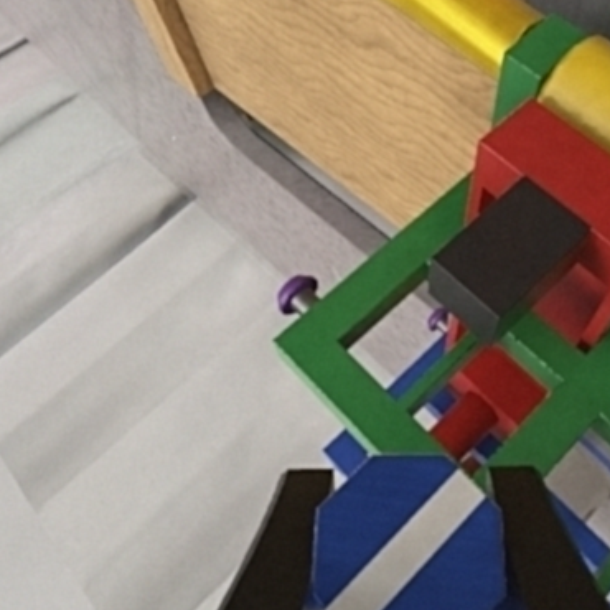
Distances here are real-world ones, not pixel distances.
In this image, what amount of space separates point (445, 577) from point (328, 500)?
0.015 m

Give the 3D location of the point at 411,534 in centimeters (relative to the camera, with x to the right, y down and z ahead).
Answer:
(1.2, 2.4, 7.6)

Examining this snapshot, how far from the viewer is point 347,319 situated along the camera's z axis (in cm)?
15.2

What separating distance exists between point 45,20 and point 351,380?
698mm

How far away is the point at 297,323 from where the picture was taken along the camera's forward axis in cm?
15.3

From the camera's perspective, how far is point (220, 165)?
1.788 ft

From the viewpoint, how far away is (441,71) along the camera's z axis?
22.8cm

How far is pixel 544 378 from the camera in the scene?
147mm

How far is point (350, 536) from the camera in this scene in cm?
7.7

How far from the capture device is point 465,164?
0.842 feet

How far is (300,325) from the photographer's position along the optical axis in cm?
15.3

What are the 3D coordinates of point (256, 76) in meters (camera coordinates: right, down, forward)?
(-0.025, -0.123, 0.373)

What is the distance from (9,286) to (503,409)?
592mm
